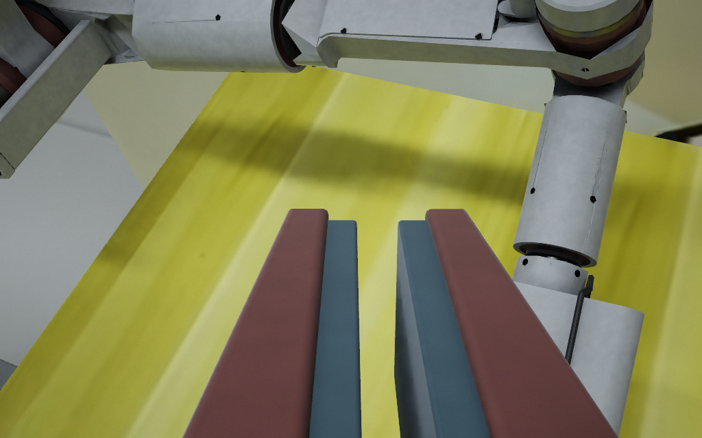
Q1. The gripper needs to line up with point (571,144); what side-to-side move does that take? (Unit: millimetres)
A1. Right by 102 millimetres.

Q2. Say whether the arm needs to shift left or right to align with point (605,212).
A2. Right.

Q3. Does point (539,290) appear on the left or right relative to the tool tip?
A3. Right.

Q4. Approach-axis distance from fingertips to point (539,290), please. (Unit: millimetres)
A4. ~220 millimetres.

Q5. In the direction the fingers point, how far is point (605,212) ahead of the jaws? (Unit: millimetres)
A5. ~249 millimetres.

